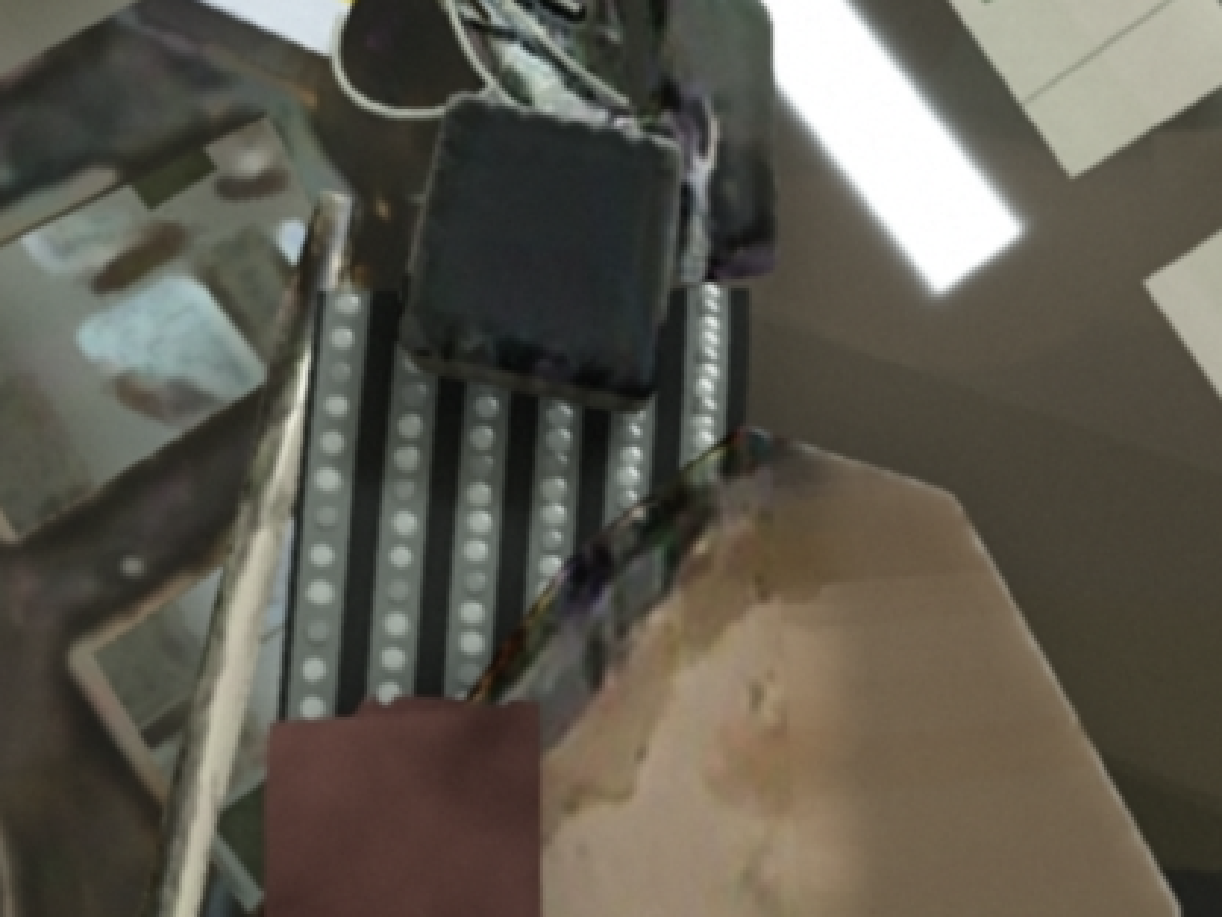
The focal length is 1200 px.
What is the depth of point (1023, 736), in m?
0.144
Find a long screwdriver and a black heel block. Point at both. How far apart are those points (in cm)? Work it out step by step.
Long screwdriver: at (257, 536), depth ≈ 14.0 cm
Black heel block: at (530, 233), depth ≈ 13.2 cm
Gap across the image ≈ 4.6 cm
Depth gap = 14.0 − 13.2 = 0.8 cm
Total distance = √(gap across the image² + depth gap²) = √(4.6² + 0.8²) = 4.7 cm
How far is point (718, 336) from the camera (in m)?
0.153
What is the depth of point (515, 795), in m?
0.133
